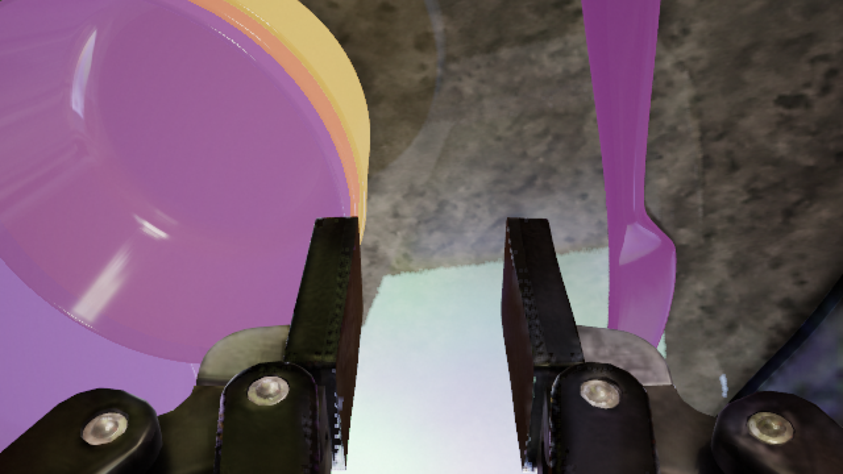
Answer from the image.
Question: Are the gripper fingertips closer than 0.1 metres to the orange bowl at pixel (297,70)?
Answer: yes

Question: Quick one: fingertip distance to the purple knife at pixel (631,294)? A rough figure will do.
Answer: Measured at the fingertips, my distance to the purple knife is 0.15 metres.

Question: Does the point at (833,357) lie closer than 0.4 metres to the tips of the claw?
Answer: yes

Question: Which side would I find the point at (827,399) on relative to my fingers, left or right?
Answer: Compared with the jaws, the point at (827,399) is off to the right.

Question: From the fingertips, how far forward (along the gripper axis) is the point at (827,399)? A rough figure will do.
Answer: The approach depth from the fingertips to the point at (827,399) is about 0.09 metres.

Question: In this image, is the point at (809,389) less than 0.45 metres from the tips of the fingers?
Answer: yes

